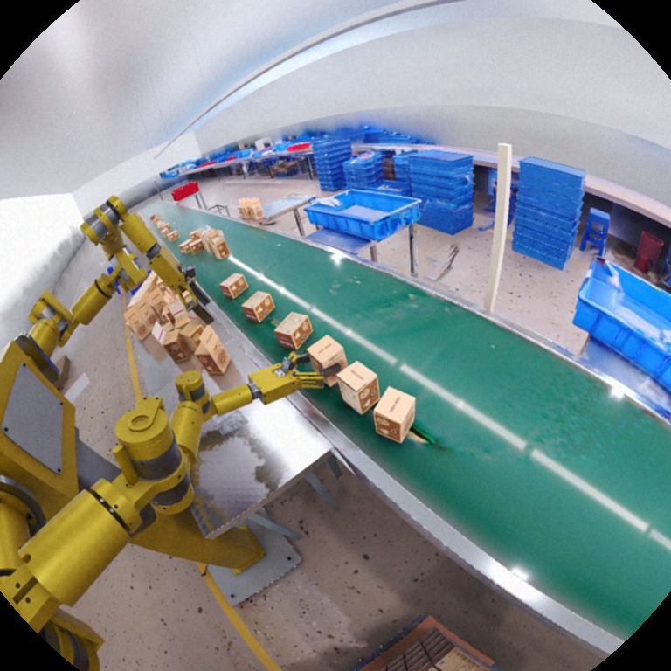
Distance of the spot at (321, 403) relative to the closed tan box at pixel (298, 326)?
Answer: About 10.9 inches.
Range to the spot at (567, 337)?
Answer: About 63.5 inches from the camera.
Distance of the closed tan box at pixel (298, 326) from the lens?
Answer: Its depth is about 37.0 inches.
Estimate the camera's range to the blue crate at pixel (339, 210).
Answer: It's 73.7 inches away.
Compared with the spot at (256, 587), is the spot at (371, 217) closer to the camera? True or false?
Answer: false
